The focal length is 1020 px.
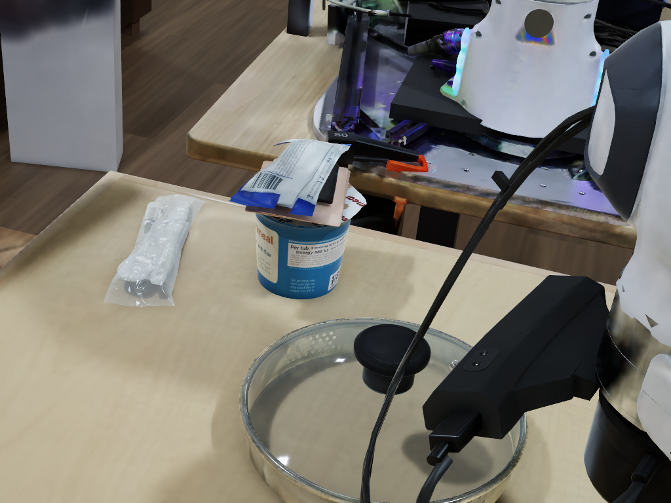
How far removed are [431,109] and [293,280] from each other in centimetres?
31.7

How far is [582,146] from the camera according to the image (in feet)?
3.524

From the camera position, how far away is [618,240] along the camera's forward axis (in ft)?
3.393

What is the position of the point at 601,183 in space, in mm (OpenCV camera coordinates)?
(123, -32, 471)

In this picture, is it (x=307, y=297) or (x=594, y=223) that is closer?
(x=307, y=297)

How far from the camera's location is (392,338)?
0.712 meters

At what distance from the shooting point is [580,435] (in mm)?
770

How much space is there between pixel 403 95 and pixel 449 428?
72.6 centimetres

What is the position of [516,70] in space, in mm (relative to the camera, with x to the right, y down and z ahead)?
(187, -187, 1054)

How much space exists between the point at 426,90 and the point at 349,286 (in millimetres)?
325

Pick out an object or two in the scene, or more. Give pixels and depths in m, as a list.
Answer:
- clear plastic packet (156, 281): 0.862 m

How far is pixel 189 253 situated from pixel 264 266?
0.089 meters

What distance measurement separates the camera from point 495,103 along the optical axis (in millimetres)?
1077

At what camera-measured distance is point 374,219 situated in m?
1.098

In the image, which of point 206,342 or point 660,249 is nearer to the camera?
point 660,249

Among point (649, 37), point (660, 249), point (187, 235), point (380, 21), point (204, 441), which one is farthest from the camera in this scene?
point (380, 21)

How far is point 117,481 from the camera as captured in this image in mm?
689

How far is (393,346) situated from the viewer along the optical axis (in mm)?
703
